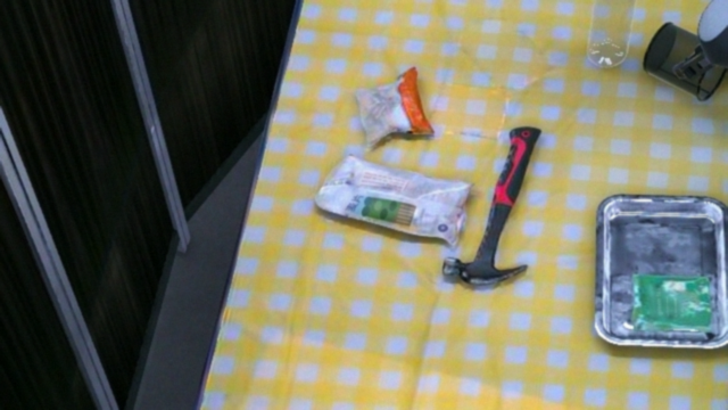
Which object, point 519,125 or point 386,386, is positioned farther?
point 519,125

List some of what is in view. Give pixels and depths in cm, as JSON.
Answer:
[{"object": "green flat packet", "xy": [655, 294], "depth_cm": 228.6}, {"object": "metal tray", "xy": [662, 248], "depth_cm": 233.6}, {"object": "white printed bag", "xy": [420, 196], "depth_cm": 238.8}, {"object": "clear bottle", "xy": [606, 33], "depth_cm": 247.8}]

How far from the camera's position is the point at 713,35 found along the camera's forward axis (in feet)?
7.031

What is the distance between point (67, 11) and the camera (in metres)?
2.557

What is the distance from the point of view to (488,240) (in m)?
2.347

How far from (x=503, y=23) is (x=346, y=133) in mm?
317

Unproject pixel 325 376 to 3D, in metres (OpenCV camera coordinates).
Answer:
(-0.051, 0.228, 2.258)

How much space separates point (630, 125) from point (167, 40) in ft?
2.973

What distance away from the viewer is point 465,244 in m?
2.370

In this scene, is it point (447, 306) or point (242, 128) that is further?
point (242, 128)

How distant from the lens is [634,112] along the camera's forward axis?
248.8 cm

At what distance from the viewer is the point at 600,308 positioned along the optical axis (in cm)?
226.4

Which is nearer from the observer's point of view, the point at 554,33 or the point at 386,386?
the point at 386,386

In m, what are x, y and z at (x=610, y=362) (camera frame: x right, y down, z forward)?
(0.325, 0.208, 2.236)

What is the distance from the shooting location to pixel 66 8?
2.550 m

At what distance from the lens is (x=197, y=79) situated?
122.77 inches

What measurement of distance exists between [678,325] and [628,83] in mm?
433

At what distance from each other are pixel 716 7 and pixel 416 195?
50.1cm
